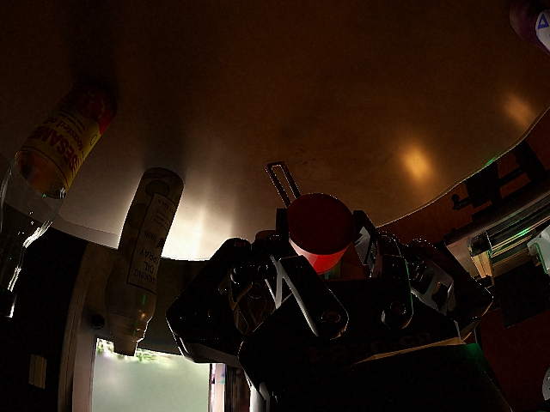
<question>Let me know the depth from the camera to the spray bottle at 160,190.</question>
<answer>roughly 244mm</answer>
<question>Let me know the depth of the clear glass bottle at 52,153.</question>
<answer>roughly 114mm</answer>
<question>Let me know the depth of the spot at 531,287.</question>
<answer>roughly 602mm</answer>
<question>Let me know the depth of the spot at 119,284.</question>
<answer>roughly 176mm</answer>
